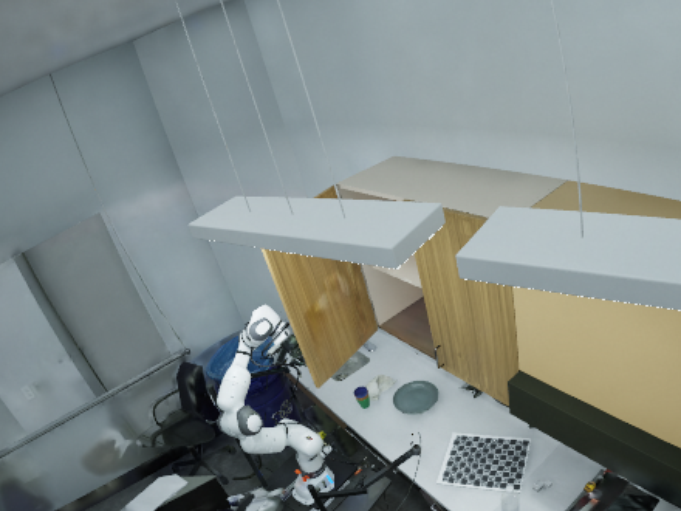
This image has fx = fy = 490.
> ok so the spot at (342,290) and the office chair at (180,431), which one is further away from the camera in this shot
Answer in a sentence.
It would be the office chair at (180,431).
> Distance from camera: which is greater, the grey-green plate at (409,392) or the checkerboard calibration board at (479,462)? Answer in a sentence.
The more distant is the grey-green plate.
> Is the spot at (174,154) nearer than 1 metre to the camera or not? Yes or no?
no
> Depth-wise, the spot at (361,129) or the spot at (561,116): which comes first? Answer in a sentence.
I'd say the spot at (561,116).
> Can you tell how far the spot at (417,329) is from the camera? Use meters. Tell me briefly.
Depth: 2.23 metres.
